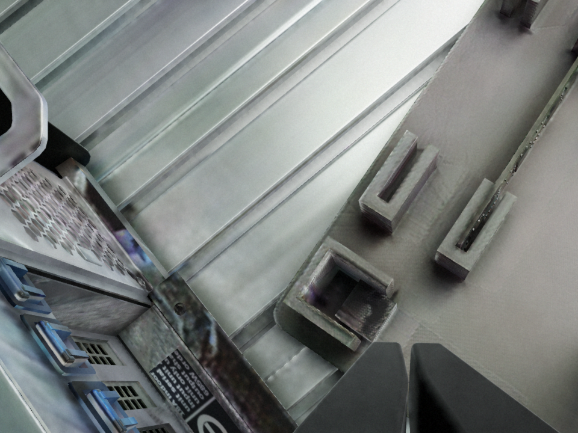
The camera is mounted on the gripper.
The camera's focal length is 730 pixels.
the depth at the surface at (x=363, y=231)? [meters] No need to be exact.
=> 0.31 metres
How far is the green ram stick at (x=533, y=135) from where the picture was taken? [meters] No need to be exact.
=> 0.29 metres
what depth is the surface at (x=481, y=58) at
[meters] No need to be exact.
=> 0.32 metres
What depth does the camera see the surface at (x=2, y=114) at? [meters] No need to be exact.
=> 0.28 metres
